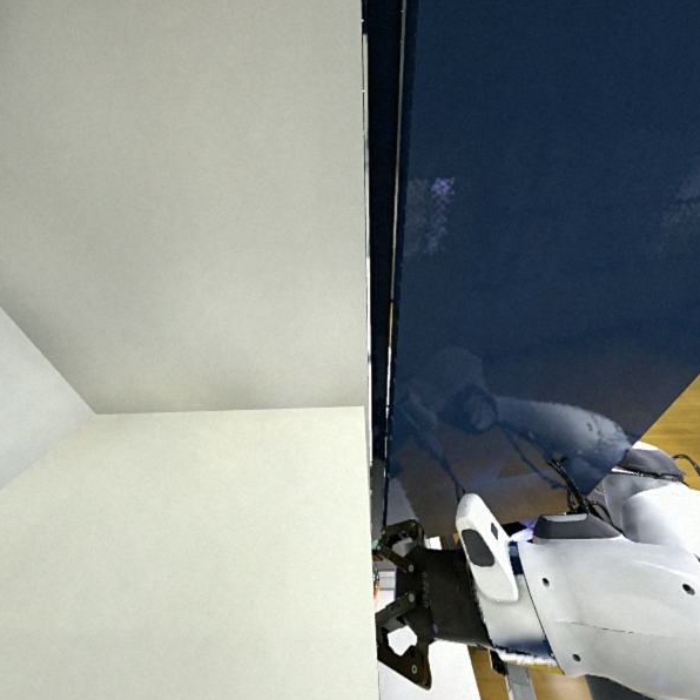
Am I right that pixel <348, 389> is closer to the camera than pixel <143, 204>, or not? No.
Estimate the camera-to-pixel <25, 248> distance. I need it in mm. 182 mm.
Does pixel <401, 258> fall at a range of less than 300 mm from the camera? Yes.
